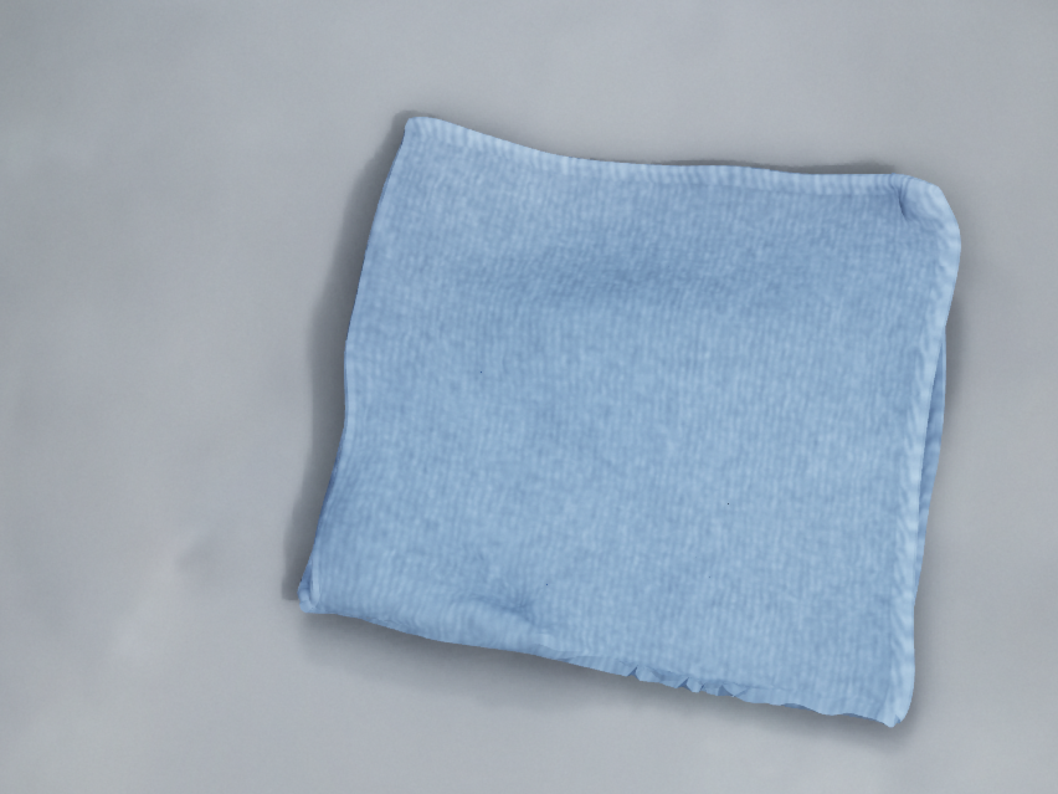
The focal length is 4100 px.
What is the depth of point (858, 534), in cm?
104.3
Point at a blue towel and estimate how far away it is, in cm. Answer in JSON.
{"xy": [586, 382], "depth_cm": 105.0}
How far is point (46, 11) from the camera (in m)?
1.102
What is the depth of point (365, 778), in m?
1.028
